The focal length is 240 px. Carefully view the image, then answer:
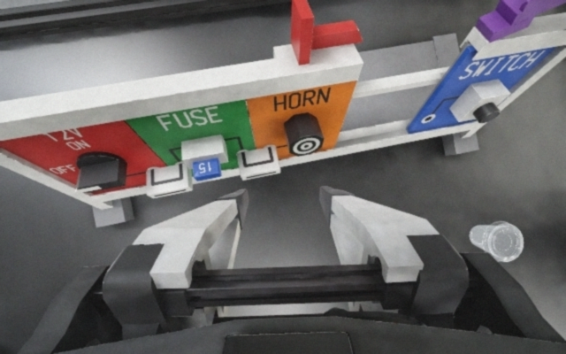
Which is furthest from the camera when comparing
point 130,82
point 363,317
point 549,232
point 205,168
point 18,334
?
point 549,232

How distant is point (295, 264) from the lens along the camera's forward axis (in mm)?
287

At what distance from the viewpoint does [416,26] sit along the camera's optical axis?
0.305 meters

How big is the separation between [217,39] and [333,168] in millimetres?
210

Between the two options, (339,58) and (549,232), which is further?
(549,232)

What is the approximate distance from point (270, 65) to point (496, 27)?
14.6 cm

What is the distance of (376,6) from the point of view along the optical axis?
0.301 meters

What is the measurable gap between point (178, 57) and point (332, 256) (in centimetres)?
30.2

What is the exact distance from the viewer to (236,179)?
284 mm

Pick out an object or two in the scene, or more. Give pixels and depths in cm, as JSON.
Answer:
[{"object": "switch panel", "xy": [480, 96], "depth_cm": 19.4}, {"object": "link", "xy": [260, 157], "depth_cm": 21.4}, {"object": "clear plastic cup", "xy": [475, 234], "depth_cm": 29.5}, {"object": "blue fuse", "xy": [208, 165], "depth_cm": 18.3}]

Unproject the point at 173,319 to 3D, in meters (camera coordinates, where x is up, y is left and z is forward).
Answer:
(-0.052, 0.040, 0.087)

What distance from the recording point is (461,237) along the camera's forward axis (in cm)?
30.5

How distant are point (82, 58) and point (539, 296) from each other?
2.095 ft

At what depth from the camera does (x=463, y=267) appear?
7.4 cm

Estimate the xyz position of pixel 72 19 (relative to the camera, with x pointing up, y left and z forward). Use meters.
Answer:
(0.167, 0.223, 0.251)

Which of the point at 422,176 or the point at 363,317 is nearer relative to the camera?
the point at 363,317

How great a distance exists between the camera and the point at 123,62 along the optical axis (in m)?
0.276

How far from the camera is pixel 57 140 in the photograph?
0.519 ft
